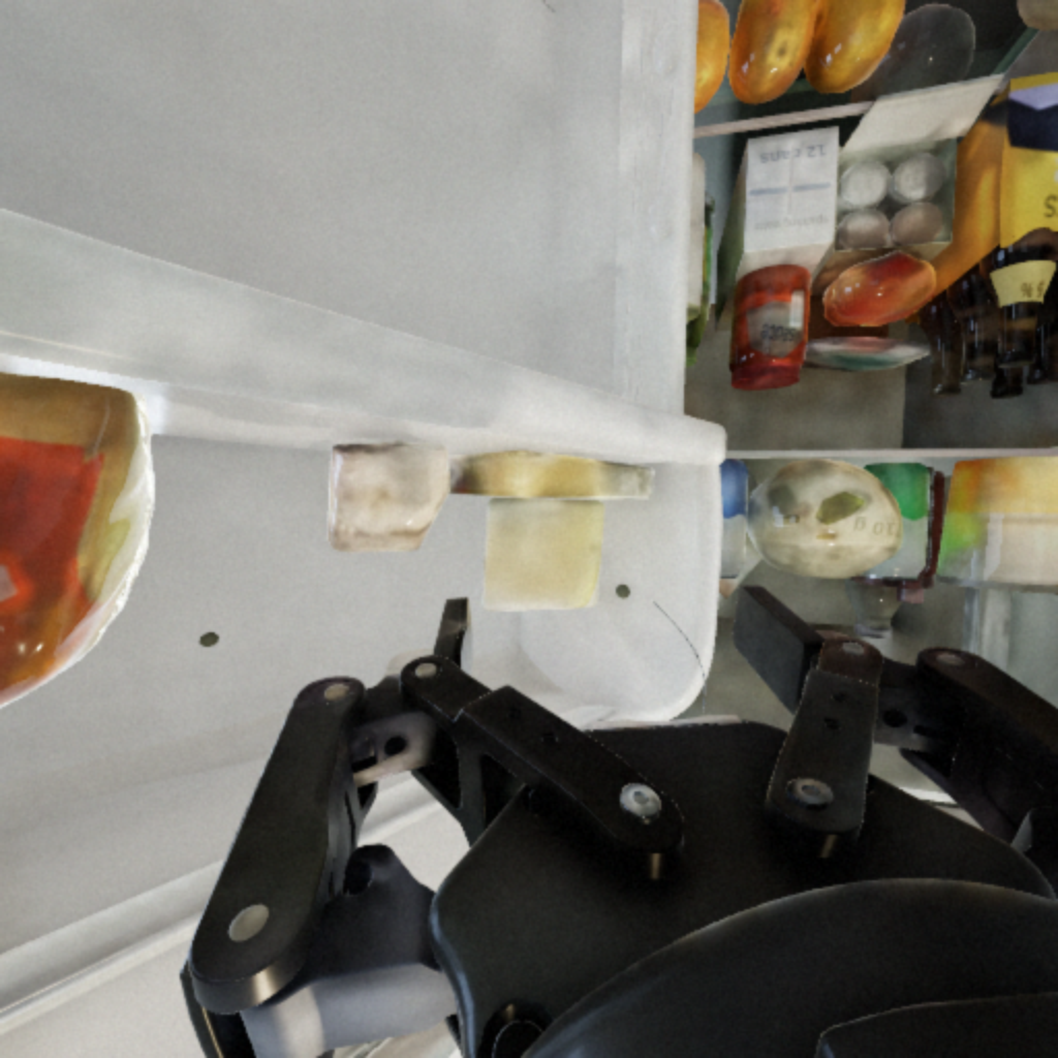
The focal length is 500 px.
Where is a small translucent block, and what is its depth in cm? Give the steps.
Position in the image: (381, 511)
Edges: (329, 495), (445, 495)
Apparent size = 445 - 329 = 116 px
Real size ~ 4.1 cm
Distance from the camera = focal length * real size / apparent size = 500 * 4.1 / 116 = 17.7 cm
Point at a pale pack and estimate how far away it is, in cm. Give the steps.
Position in the image: (534, 552)
Edges: (486, 553), (601, 558)
Apparent size = sqrt((601 - 486)**2 + (558 - 553)**2) = 115 px
Real size ~ 4.4 cm
Distance from the camera = focal length * real size / apparent size = 500 * 4.4 / 115 = 19.1 cm
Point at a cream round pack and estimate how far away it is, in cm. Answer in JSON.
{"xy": [815, 494], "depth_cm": 48.2}
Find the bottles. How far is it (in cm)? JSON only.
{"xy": [970, 329], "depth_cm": 51.8}
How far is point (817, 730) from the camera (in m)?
0.086
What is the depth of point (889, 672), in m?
0.117
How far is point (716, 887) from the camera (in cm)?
6.7
